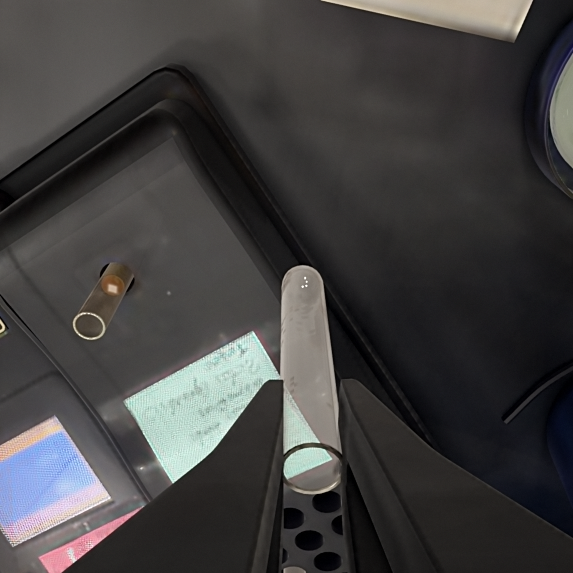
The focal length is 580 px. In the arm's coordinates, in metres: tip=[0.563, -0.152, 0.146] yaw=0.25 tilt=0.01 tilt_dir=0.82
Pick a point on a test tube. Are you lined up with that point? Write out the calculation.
Test tube: at (96, 319)
Spot straight below the gripper: (293, 139)
Gap right in the picture ≈ -0.077 m
Gap up in the picture ≈ -0.046 m
Picture right, in the arm's axes = (cos(yaw), sin(yaw)) = (cos(0.25), sin(0.25)) = (0.969, 0.247)
Picture up, in the arm's axes = (-sin(yaw), cos(yaw)) = (-0.247, 0.969)
Move = gap right × picture right + gap up × picture up = -0.077 × (0.969, 0.247) + (-0.046) × (-0.247, 0.969) = (-0.063, -0.064) m
Goal = tip + move = (0.563, -0.152) + (-0.063, -0.064) = (0.500, -0.216) m
Length of the move = √((-0.063)² + (-0.064)²) = 0.090 m
Lined up (within 0.02 m)? 0.090 ≥ 0.02, so no
